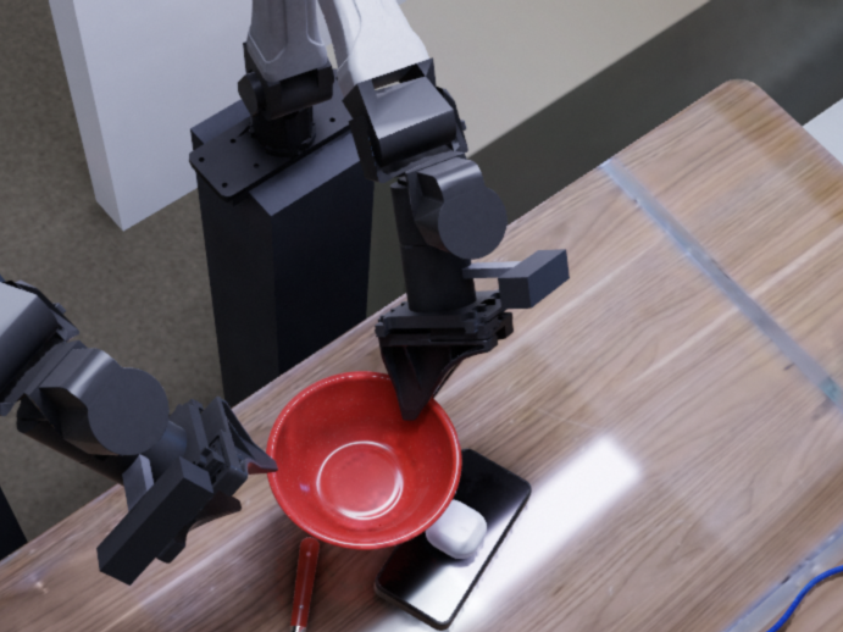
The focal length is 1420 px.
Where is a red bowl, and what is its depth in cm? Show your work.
Position in the image: (381, 493)
Edge pixels: (277, 417), (447, 506)
Span in pixels = sqrt((447 - 277)^2 + (506 - 417)^2) = 192 px
Actual span ≈ 16.2 cm
Depth = focal length * actual span / span in pixels = 1420 * 16.2 / 192 = 119.8 cm
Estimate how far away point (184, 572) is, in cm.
127.3
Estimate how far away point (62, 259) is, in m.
2.411
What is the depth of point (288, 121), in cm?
143.1
